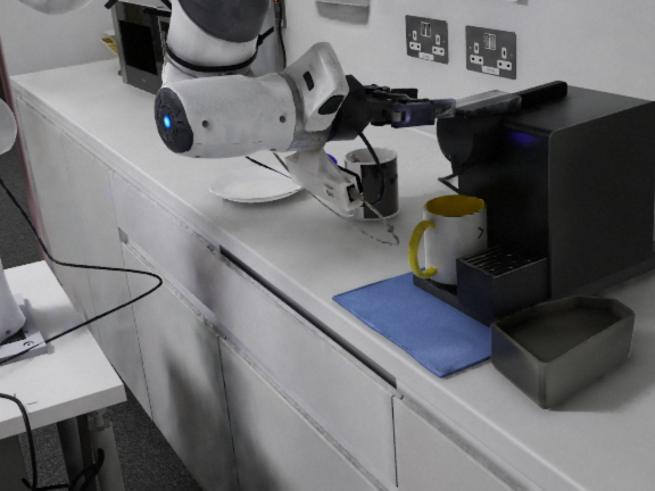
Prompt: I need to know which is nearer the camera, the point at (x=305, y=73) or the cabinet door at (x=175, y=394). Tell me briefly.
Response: Should be the point at (x=305, y=73).

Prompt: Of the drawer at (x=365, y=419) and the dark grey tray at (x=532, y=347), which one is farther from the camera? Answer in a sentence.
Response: The drawer is the more distant one.

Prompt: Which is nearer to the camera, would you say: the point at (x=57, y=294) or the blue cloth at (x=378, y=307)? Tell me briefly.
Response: Going with the blue cloth at (x=378, y=307).

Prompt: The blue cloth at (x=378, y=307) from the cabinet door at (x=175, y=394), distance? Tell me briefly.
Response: Around 102.9 centimeters, point to point.

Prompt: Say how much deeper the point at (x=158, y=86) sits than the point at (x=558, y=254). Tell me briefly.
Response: 129.4 centimeters behind.

